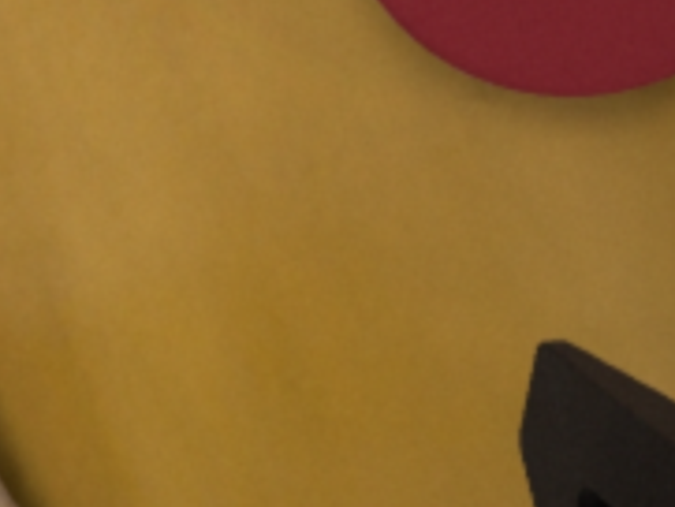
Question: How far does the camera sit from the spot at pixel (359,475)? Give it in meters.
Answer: 0.249 meters

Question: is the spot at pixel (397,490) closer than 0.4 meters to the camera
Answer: yes

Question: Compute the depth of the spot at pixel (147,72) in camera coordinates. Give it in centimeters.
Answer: 25.4 centimeters

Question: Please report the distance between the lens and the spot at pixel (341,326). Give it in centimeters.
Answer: 24.2 centimeters

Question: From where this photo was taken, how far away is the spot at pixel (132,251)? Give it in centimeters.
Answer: 27.0 centimeters

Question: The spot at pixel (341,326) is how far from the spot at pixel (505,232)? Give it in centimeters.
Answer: 4.4 centimeters

